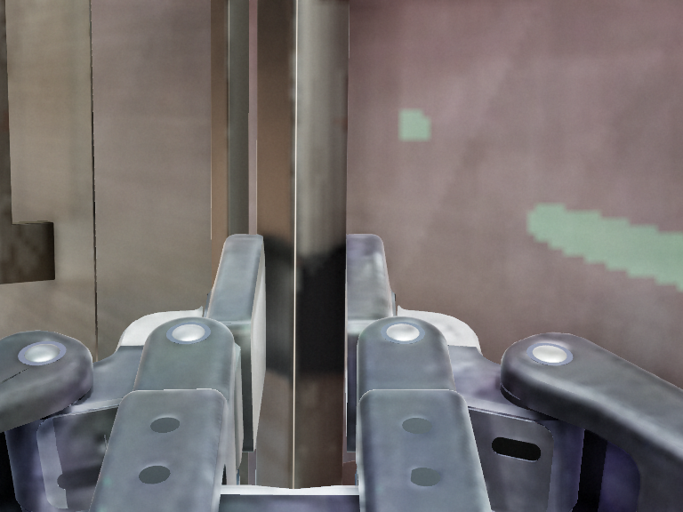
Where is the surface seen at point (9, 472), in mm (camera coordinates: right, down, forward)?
(-45, 30, 139)

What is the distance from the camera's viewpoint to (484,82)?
178 millimetres

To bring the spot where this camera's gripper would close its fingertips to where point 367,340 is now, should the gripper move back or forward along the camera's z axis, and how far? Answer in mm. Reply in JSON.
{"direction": "back", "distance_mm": 47}

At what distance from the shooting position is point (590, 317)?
161 millimetres

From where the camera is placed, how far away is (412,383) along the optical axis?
0.405 feet

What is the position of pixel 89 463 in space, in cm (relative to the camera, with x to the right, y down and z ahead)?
(-3.3, 2.7, 13.2)

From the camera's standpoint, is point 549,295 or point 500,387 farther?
point 549,295

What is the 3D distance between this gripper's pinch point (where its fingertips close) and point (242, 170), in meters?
0.156

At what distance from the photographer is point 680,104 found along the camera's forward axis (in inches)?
5.69

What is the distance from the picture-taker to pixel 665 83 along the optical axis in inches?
5.76

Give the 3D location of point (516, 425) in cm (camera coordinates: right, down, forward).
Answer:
(2.2, 2.1, 12.9)

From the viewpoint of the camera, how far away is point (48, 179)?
593mm

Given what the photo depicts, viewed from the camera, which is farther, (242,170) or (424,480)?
(242,170)

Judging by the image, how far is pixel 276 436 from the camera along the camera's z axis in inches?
6.92

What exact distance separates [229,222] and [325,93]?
6.67 inches

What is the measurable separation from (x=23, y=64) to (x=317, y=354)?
502 mm

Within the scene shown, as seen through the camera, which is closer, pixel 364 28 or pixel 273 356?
pixel 273 356

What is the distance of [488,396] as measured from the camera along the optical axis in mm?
131

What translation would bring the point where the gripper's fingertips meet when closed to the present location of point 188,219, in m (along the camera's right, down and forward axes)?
(-0.059, -0.022, 0.256)

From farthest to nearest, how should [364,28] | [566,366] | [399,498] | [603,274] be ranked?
[364,28], [603,274], [566,366], [399,498]

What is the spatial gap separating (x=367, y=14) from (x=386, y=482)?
0.420ft

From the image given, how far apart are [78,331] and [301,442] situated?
417 mm

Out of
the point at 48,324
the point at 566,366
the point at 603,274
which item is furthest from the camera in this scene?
the point at 48,324

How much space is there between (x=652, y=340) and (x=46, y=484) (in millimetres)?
88

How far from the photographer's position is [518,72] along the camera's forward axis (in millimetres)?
171

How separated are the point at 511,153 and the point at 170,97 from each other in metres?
0.295

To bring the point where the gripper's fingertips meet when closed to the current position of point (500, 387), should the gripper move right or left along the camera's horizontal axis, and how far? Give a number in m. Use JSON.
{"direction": "right", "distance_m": 0.028}
